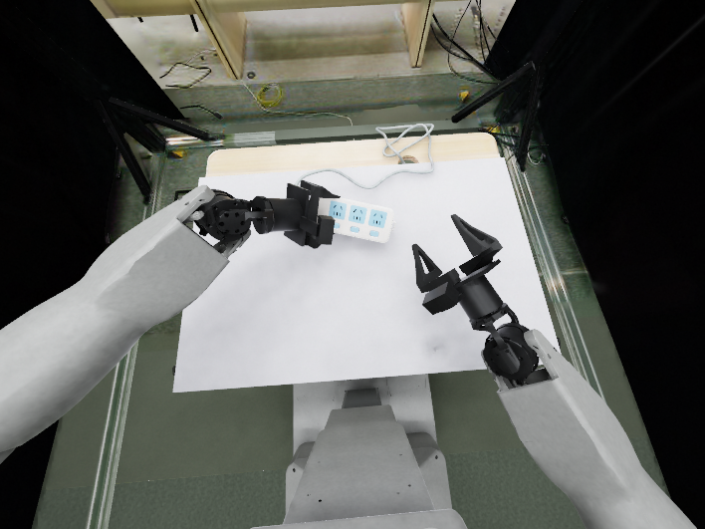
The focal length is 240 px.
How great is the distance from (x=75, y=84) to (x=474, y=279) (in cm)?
167.8

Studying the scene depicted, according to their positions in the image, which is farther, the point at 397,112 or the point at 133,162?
the point at 397,112

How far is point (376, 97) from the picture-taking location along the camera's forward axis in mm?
1487

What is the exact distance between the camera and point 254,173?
2.101ft

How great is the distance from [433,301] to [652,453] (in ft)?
5.107

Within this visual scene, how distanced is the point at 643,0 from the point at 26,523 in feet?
10.276

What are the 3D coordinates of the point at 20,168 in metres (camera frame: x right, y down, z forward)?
(-1.343, -0.397, 1.013)

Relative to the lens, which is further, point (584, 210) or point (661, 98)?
point (584, 210)

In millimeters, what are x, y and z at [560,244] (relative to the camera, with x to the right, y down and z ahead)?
(1124, -115, 1204)

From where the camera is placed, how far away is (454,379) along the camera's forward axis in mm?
1085

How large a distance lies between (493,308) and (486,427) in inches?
40.45

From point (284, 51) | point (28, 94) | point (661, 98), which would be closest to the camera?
point (661, 98)

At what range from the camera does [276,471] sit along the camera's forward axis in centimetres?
104.3

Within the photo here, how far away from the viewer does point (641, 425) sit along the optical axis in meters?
1.000

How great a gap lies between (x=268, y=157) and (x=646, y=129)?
1.393 metres

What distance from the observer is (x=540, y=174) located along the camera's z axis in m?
1.304

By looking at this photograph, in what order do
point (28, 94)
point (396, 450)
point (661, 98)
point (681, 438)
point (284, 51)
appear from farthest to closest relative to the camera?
1. point (284, 51)
2. point (28, 94)
3. point (681, 438)
4. point (661, 98)
5. point (396, 450)

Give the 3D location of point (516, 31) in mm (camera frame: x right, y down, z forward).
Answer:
(881, -1249, 1166)

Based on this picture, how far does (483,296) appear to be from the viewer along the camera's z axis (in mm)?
344

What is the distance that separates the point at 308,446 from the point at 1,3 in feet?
5.742

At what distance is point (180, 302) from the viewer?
319mm

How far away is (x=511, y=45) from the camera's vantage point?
4.004 feet

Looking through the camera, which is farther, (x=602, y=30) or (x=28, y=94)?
(x=28, y=94)
